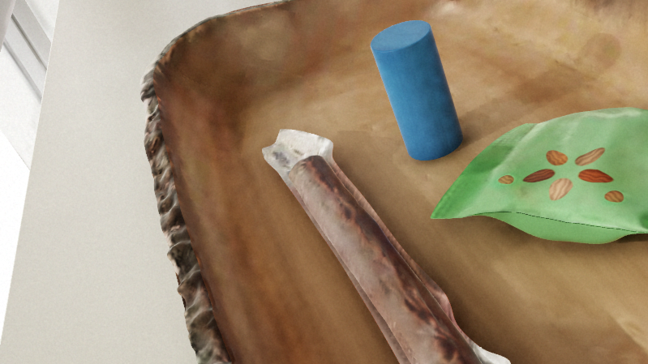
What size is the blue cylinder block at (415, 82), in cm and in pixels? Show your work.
Real size ≈ 6.6 cm
Endpoints: (396, 24), (441, 157)
Size in the image = √((441 − 396)² + (157 − 24)²) = 140 px
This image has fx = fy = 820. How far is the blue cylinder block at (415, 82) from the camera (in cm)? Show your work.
Depth = focal length × real size ÷ size in the image = 820 × 6.6 ÷ 140 = 38.7 cm
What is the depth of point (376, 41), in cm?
38.0
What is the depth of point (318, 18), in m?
0.54
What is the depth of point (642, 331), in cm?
28.3
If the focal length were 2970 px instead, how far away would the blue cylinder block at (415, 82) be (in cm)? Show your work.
Depth = focal length × real size ÷ size in the image = 2970 × 6.6 ÷ 140 = 140.0 cm
